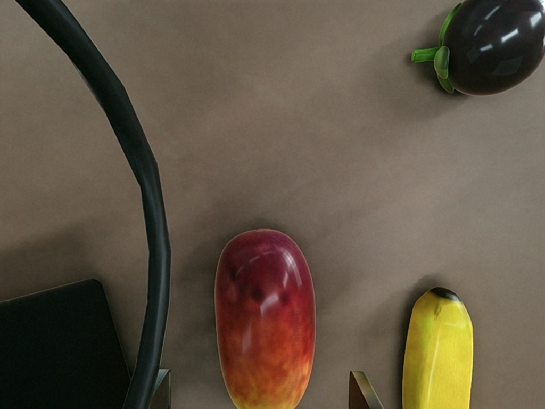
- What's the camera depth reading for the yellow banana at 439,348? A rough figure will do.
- 18 cm.
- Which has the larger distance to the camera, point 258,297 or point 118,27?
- Point 118,27.
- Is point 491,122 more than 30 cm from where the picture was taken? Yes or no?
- No.
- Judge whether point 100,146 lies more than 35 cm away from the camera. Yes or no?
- No.
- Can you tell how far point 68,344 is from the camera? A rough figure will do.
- 17 cm.
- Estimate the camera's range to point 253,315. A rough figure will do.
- 16 cm.
